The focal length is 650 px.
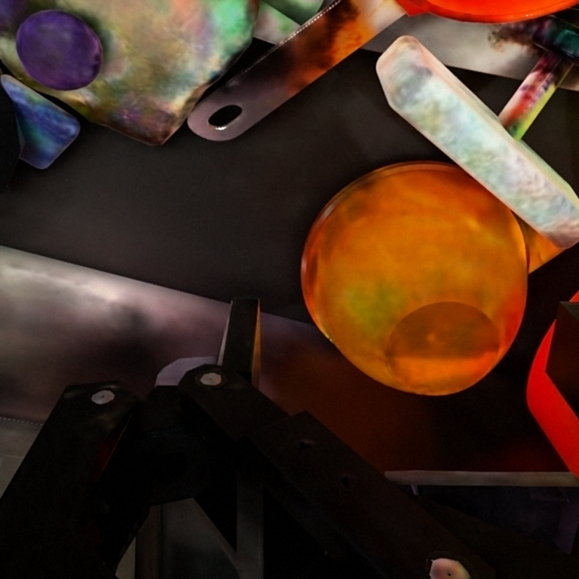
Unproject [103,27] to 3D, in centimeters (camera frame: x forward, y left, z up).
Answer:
(15.5, 4.4, 6.2)

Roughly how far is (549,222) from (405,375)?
56 mm

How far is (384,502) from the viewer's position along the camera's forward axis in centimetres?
8.3

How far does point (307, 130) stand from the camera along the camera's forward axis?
199 millimetres

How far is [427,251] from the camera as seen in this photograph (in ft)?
0.58

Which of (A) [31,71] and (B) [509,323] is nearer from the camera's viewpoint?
(A) [31,71]

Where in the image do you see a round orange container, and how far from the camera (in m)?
(427,229), 0.180 m

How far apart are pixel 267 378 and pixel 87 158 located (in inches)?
3.38

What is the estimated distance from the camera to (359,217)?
193mm

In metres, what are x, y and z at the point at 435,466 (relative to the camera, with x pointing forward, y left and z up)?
(0.201, -0.045, -0.055)

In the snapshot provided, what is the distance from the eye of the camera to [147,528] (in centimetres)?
20.6

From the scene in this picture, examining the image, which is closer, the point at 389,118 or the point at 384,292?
the point at 384,292

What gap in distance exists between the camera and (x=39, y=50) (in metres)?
0.15

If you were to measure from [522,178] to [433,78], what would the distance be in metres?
0.04

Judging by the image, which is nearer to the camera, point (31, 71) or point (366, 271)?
point (31, 71)

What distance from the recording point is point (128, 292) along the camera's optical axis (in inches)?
8.34

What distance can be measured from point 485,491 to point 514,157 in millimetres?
87

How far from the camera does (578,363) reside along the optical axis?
15.0 centimetres
